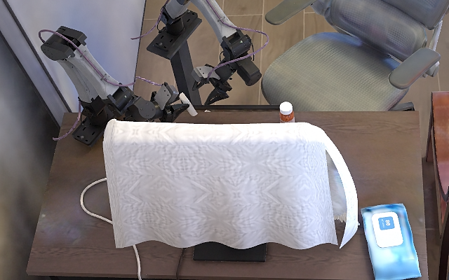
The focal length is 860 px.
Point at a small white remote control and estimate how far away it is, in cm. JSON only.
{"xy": [184, 99], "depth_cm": 273.8}
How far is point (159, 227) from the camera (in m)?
2.50
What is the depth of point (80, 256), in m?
2.64
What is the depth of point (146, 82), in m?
4.00
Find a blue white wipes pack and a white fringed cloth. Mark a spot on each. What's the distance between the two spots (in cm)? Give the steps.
Blue white wipes pack: pixel (400, 248), depth ≈ 247.6 cm
White fringed cloth: pixel (229, 203), depth ≈ 239.0 cm
Offset across the image ≈ 51.4 cm
Depth offset = 247.6 − 239.0 = 8.6 cm
Straight-line distance = √(offset across the image² + depth offset²) = √(51.4² + 8.6²) = 52.1 cm
